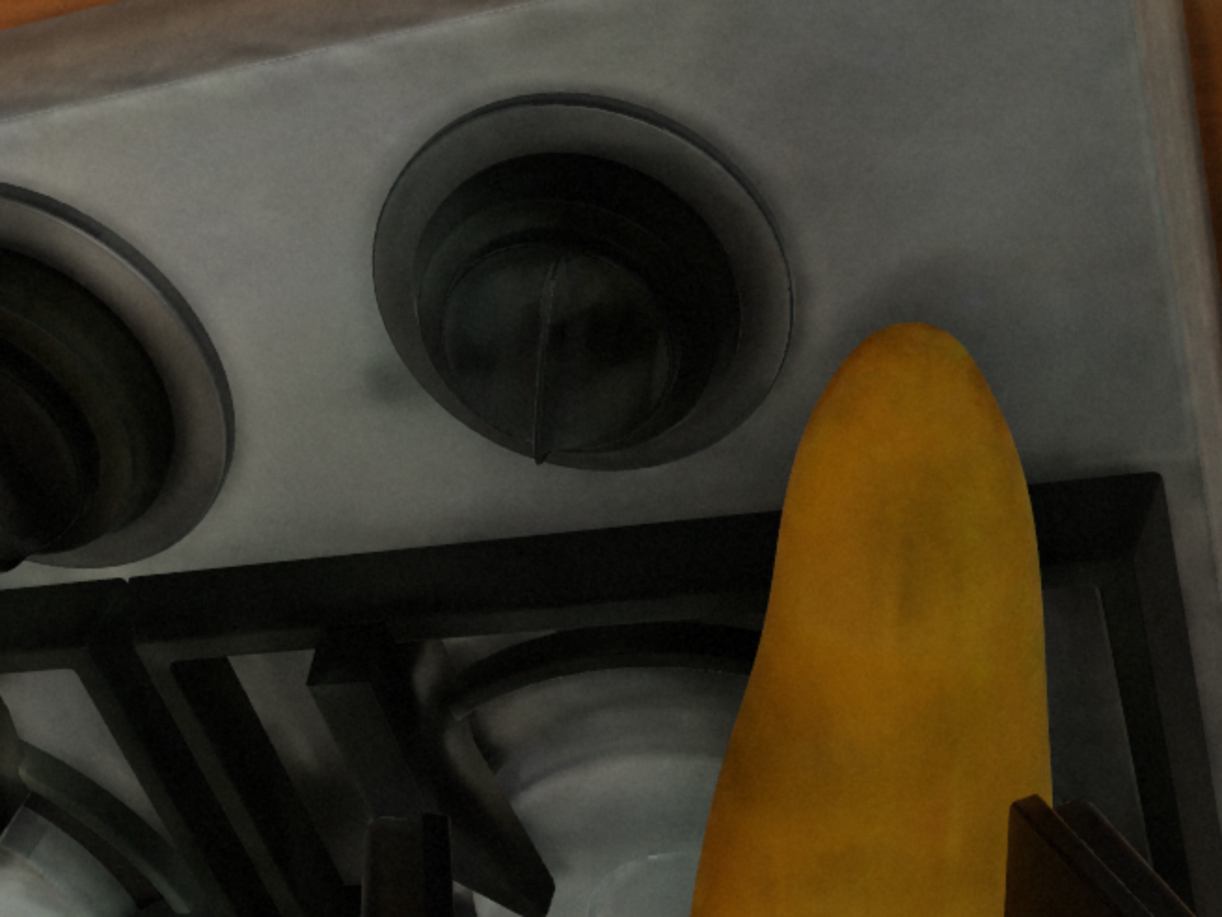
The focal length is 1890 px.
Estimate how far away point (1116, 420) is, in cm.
21.3
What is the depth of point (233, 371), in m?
0.242
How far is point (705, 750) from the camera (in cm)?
25.4
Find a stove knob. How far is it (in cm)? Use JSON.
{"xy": [559, 342], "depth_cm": 20.6}
